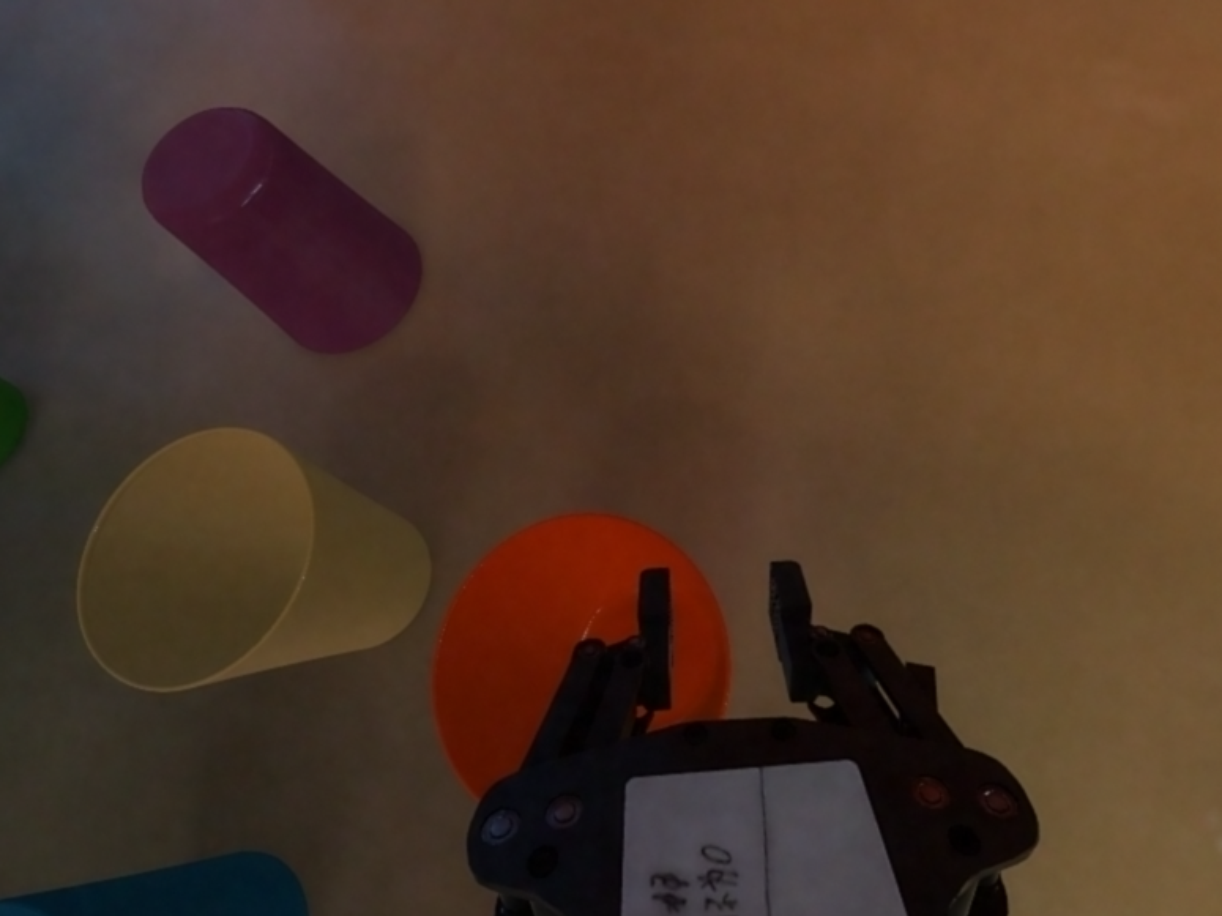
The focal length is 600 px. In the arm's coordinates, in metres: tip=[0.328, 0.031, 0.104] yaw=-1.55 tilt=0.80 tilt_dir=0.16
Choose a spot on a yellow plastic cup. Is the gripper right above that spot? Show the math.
Yellow plastic cup: at (316, 557)
Spot straight below the gripper: (740, 612)
Error right in the picture ≈ -0.117 m
Error up in the picture ≈ 0.018 m
Picture right, in the arm's axes = (cos(yaw), sin(yaw)) = (cos(-1.55), sin(-1.55)) = (0.021, -1.000)
Picture up, in the arm's axes = (-sin(yaw), cos(yaw)) = (1.000, 0.021)
Move = error right * picture right + error up * picture up = -0.117 * (0.021, -1.000) + 0.018 * (1.000, 0.021) = (0.016, 0.117) m
Target = tip + move = (0.328, 0.031) + (0.016, 0.117) = (0.344, 0.148) m
Distance to move = sqrt(0.016^2 + 0.117^2) = 0.118 m
Lined up (within 0.02 m)? 0.118 >= 0.02, so no
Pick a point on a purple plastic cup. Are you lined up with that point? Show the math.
Purple plastic cup: at (259, 193)
Spot straight below the gripper: (740, 612)
Error right in the picture ≈ -0.163 m
Error up in the picture ≈ 0.159 m
Picture right, in the arm's axes = (cos(yaw), sin(yaw)) = (cos(-1.55), sin(-1.55)) = (0.021, -1.000)
Picture up, in the arm's axes = (-sin(yaw), cos(yaw)) = (1.000, 0.021)
Move = error right * picture right + error up * picture up = -0.163 * (0.021, -1.000) + 0.159 * (1.000, 0.021) = (0.156, 0.166) m
Target = tip + move = (0.328, 0.031) + (0.156, 0.166) = (0.484, 0.197) m
Distance to move = sqrt(0.156^2 + 0.166^2) = 0.228 m
Lined up (within 0.02 m)? 0.228 >= 0.02, so no
